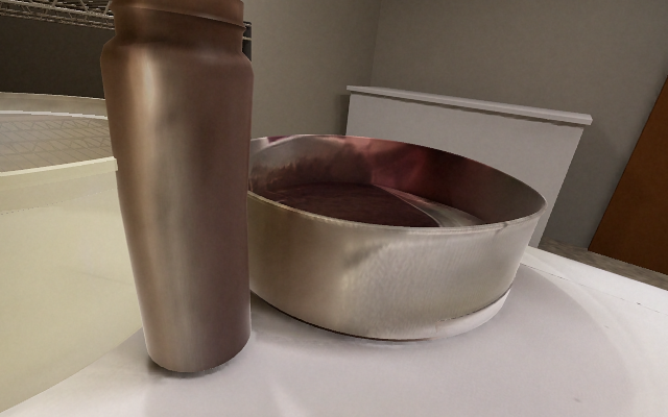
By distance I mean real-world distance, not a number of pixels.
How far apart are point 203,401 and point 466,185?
357 millimetres

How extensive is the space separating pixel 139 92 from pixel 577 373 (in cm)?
30.1

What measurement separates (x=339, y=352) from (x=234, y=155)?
0.144 metres

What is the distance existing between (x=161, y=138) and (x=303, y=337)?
15.7cm

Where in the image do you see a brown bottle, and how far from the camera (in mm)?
(147, 73), 124 mm

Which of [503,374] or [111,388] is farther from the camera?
[503,374]

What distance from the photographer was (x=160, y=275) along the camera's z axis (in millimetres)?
162

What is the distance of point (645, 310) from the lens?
296 mm

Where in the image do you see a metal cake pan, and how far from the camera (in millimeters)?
(314, 270), 214 millimeters

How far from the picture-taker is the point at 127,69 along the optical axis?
125mm

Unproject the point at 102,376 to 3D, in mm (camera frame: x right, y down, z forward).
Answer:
(-130, 95, 185)

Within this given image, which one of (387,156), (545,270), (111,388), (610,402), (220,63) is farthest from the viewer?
(387,156)

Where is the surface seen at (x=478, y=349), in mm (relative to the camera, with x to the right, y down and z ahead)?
(102, 100, 232)

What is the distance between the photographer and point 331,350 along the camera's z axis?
0.715ft

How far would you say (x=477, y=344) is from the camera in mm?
236

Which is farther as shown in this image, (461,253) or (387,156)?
(387,156)

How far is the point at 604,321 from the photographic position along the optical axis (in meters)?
0.275

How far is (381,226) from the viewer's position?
18.9 centimetres

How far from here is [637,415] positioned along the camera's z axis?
196mm
